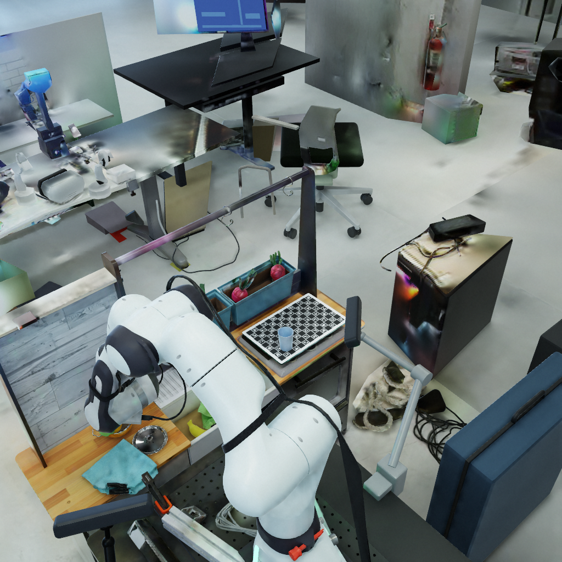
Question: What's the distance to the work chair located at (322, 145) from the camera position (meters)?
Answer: 3.10 m

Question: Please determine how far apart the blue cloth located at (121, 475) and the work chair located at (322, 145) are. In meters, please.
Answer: 2.00 m

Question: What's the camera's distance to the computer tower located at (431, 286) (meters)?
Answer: 2.39 m

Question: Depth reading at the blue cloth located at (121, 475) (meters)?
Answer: 1.63 m

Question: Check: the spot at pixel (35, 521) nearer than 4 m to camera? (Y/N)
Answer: Y

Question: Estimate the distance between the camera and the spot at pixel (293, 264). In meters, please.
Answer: 3.27 m

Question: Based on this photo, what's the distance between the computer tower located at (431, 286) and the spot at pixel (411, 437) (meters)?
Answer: 0.60 m

